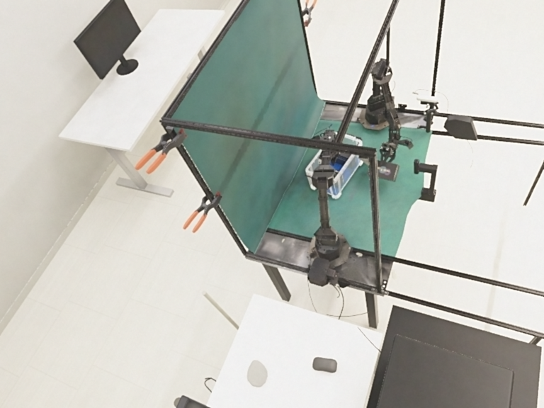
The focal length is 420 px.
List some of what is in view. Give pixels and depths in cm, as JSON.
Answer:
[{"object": "light grey disc", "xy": [256, 367], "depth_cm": 192.0}, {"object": "mouse", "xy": [318, 365], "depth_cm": 184.6}]

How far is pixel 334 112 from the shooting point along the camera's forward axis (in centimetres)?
267.7

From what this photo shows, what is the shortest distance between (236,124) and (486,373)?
1340 millimetres

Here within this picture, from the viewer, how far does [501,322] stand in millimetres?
1765

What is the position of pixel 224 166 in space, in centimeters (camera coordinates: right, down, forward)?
(-20.8, -16.2, 183.4)

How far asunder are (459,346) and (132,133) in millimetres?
2461

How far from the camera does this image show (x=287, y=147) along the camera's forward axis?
7.992 feet

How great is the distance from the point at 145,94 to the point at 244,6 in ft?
5.777

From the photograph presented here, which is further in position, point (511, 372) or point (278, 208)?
point (278, 208)

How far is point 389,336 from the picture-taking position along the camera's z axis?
1.867m

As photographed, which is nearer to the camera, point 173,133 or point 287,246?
point 173,133

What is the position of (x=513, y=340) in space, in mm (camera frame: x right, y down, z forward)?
(1002, 565, 1746)

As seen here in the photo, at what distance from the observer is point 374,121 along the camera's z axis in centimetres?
248.0

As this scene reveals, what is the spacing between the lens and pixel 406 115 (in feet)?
8.295

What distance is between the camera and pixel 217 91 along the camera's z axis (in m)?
1.669

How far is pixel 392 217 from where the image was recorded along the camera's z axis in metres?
2.171

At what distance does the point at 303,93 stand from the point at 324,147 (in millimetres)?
1386

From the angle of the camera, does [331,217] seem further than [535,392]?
Yes
